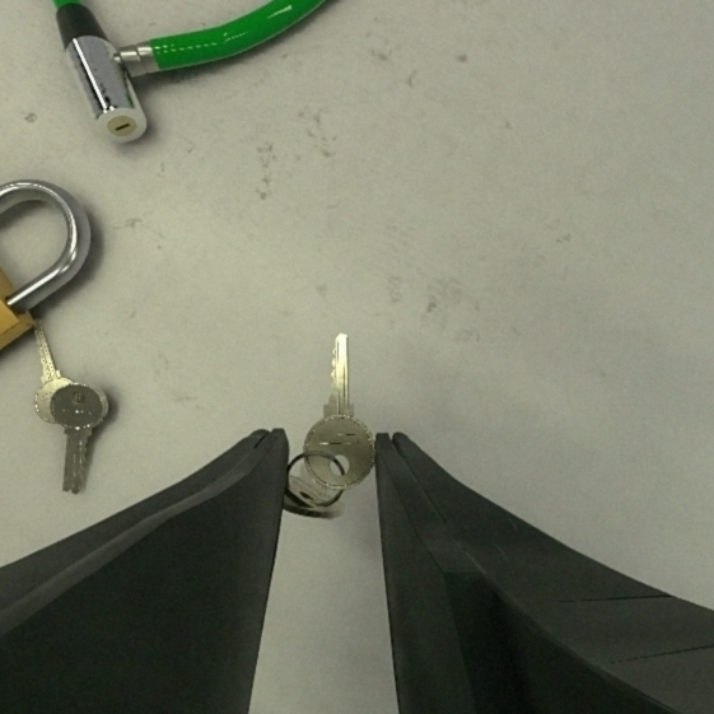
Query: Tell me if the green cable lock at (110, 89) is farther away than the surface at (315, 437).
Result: yes
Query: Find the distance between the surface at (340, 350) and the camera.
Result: about 0.121 meters
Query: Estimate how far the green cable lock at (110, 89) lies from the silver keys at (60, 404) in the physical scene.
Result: about 0.142 meters
